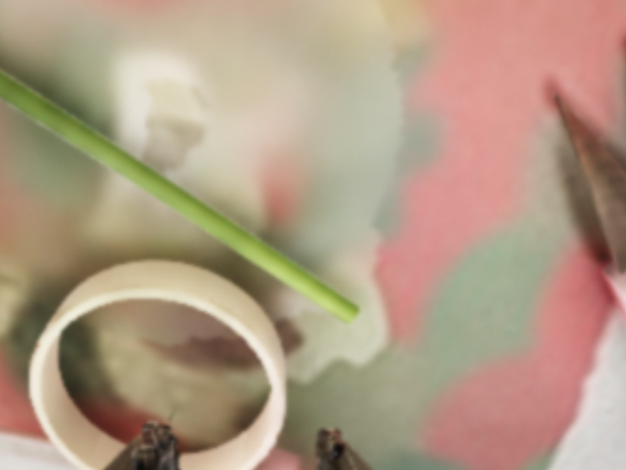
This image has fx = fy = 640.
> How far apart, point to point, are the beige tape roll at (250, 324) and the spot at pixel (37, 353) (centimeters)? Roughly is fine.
Looks like 4 cm.
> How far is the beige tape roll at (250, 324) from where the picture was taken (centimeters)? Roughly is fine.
The camera is 11 cm from the beige tape roll at (250, 324).
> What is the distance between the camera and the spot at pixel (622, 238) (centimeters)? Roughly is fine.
Close to 12 cm.
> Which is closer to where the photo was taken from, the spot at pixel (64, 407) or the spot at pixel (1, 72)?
It's the spot at pixel (1, 72).
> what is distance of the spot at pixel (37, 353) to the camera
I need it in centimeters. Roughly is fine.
11 cm or so.
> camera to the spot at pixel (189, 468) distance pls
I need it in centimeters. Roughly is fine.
Depth: 13 cm.
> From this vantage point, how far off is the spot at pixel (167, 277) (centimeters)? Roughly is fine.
Roughly 11 cm.
